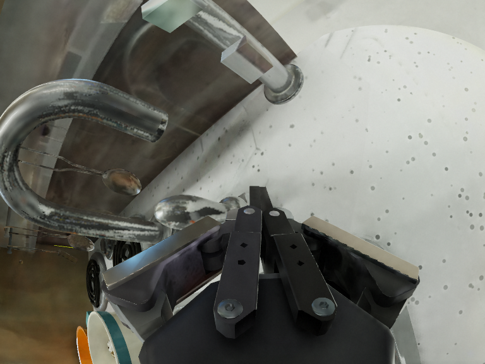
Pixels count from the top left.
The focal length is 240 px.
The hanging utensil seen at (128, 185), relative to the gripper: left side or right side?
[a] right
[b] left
[b]
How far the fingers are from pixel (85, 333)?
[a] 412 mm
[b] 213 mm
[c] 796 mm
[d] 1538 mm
[a]
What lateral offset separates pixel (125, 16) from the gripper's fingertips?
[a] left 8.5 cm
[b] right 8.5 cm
[a]
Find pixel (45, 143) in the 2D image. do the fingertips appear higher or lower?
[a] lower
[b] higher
[a]
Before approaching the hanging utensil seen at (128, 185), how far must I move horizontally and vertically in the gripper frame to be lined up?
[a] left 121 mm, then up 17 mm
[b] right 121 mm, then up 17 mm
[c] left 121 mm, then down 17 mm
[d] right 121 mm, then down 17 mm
[c]
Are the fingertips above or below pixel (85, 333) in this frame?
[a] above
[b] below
[a]
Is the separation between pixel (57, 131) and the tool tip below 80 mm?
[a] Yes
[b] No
[b]
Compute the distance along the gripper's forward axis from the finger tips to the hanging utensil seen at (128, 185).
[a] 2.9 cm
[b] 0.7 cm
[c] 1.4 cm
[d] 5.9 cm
[d]
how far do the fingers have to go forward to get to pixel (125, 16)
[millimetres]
11 mm
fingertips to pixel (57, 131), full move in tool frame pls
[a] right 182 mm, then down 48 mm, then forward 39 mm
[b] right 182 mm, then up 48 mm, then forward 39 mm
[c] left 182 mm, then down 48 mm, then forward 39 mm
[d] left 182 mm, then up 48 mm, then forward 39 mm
[d]
